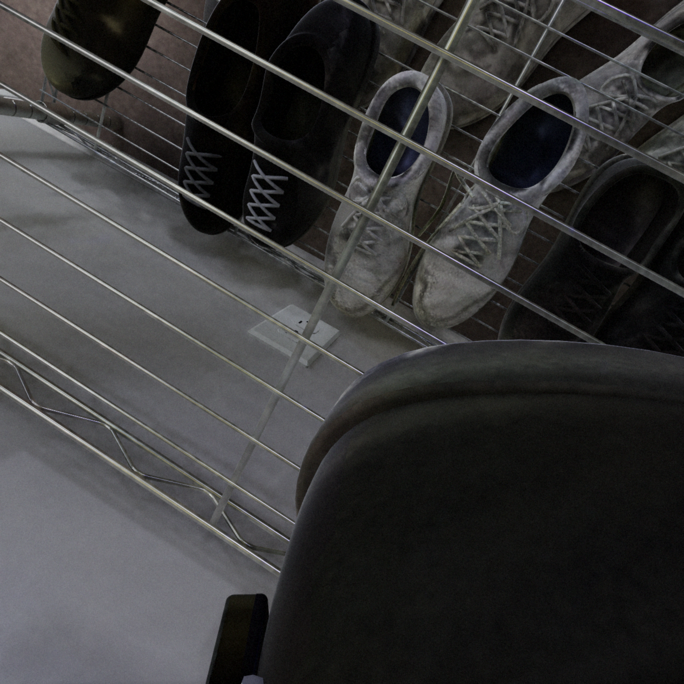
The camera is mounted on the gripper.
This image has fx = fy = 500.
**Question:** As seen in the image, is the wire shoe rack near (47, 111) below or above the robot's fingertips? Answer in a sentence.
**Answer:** In the image, the wire shoe rack near (47, 111) is above the robot's fingertips.

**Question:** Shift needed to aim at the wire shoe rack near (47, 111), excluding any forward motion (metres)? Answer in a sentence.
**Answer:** The offset is 0.121 m to the left and 0.107 m up.

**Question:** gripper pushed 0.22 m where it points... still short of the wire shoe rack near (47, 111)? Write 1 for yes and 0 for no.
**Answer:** 0

